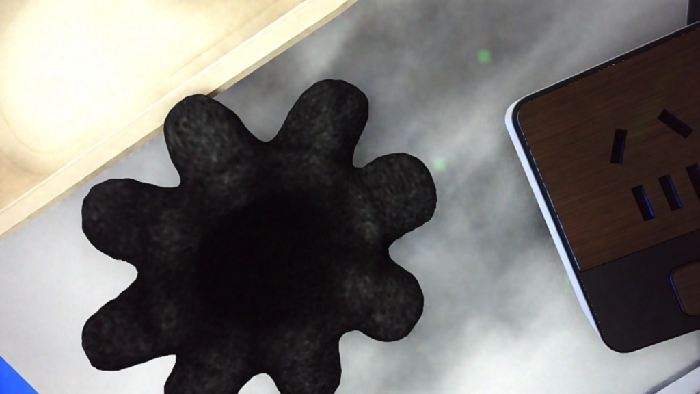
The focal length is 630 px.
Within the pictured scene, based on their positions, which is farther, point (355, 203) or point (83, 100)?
point (83, 100)

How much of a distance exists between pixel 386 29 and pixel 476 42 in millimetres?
28

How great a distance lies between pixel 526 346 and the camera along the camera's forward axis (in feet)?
0.638

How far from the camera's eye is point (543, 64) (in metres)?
0.185

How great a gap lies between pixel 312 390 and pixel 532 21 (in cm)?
12.2

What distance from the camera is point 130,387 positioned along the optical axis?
8.77 inches

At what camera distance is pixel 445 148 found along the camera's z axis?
0.633ft

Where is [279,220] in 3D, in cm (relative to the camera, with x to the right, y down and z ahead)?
(-2.0, 0.7, 17.7)

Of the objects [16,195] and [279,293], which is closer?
[279,293]

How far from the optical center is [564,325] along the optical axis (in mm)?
192

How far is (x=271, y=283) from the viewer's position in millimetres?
175

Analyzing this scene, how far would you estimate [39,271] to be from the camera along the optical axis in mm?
225

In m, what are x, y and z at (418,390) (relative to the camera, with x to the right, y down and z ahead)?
(0.022, 0.062, 0.203)

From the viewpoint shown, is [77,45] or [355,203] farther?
[77,45]

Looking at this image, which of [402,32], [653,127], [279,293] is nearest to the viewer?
[653,127]

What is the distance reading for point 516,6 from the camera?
0.606ft

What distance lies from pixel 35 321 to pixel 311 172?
138 mm

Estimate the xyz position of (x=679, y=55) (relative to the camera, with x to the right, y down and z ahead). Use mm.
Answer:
(75, -32, 144)

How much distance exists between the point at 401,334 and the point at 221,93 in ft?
0.322

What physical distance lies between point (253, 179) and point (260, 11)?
71 millimetres

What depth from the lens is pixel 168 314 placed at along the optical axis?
0.150m

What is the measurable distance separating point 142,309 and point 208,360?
0.067 ft

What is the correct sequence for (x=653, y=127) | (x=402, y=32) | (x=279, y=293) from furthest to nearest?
(x=402, y=32), (x=279, y=293), (x=653, y=127)
